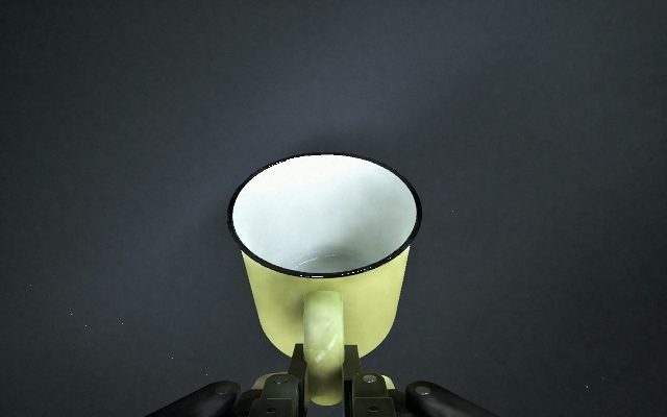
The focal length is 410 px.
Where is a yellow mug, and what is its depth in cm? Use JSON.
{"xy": [348, 242], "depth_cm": 27.4}
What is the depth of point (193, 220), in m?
0.29
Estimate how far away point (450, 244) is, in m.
0.29
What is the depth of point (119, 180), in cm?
29.1
